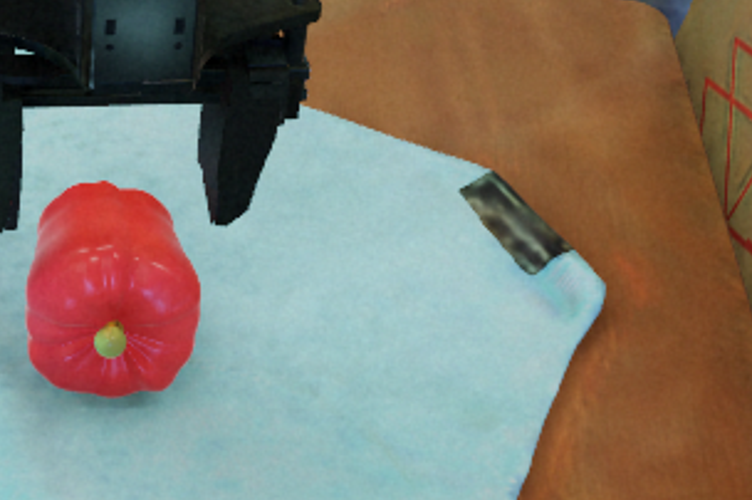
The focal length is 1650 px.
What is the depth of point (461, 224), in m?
0.537
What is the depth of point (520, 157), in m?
0.577
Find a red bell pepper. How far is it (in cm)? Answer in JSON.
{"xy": [85, 323], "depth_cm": 43.5}
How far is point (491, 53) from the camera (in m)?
0.632
